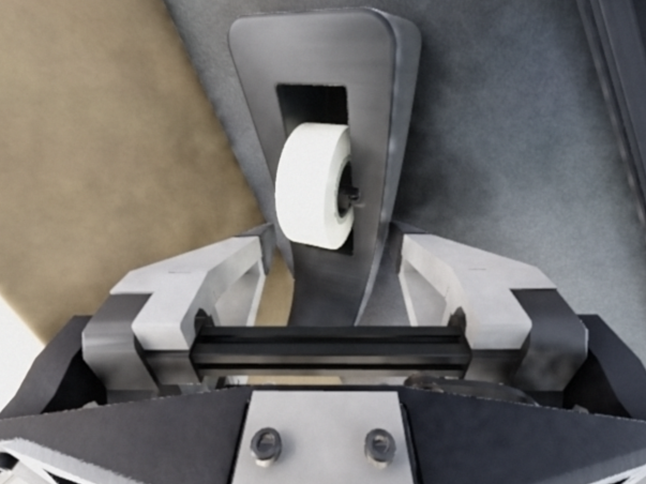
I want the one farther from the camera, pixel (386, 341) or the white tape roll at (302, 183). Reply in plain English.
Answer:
The white tape roll at (302, 183) is further away.
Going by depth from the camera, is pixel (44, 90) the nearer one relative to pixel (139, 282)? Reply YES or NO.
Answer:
NO
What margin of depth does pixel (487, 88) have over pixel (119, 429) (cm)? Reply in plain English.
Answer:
7.0 cm, approximately.
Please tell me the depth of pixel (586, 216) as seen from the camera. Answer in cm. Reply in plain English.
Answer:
It's 13.6 cm away.
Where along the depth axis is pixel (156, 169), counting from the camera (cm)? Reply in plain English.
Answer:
Pixel (156, 169) sits about 14.4 cm away.
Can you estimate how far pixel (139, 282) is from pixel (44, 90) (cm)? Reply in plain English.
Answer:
~8.6 cm
